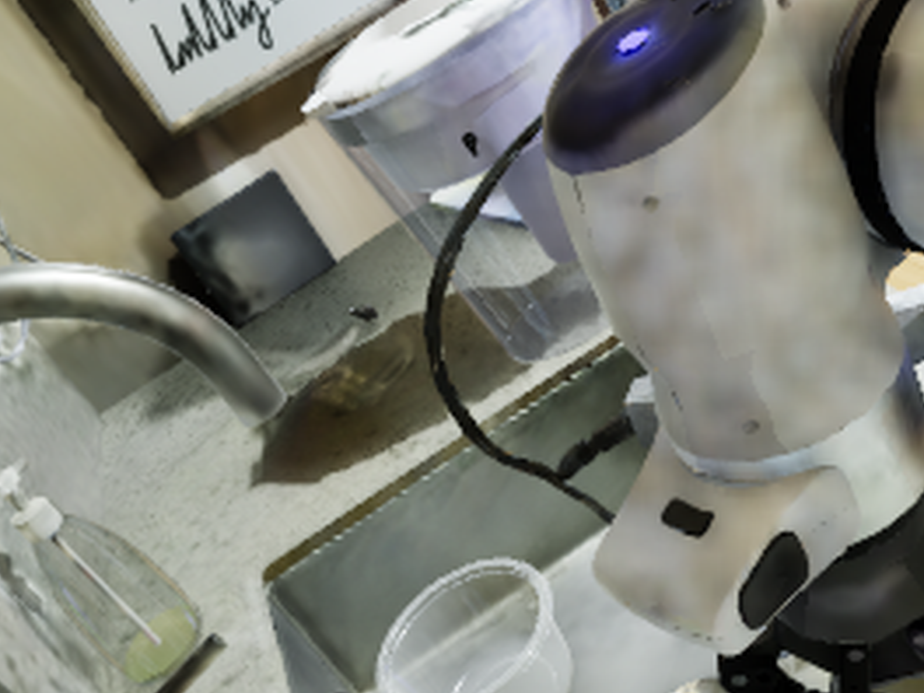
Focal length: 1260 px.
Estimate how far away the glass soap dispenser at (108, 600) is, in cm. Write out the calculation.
Physical span: about 6.3 cm
Opposite edges: (80, 629), (149, 560)
Span in pixels = sqrt((149 - 80)^2 + (629 - 560)^2) = 98 px
Depth = focal length * physical span / span in pixels = 1260 * 6.3 / 98 = 81.0 cm
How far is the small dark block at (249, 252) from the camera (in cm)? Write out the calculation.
Physical span: about 12.7 cm
Opposite edges: (203, 283), (307, 214)
Span in pixels = sqrt((307 - 203)^2 + (283 - 214)^2) = 125 px
Depth = focal length * physical span / span in pixels = 1260 * 12.7 / 125 = 128.0 cm
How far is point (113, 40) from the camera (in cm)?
116.6
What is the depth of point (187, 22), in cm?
118.6
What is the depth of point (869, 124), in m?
0.384
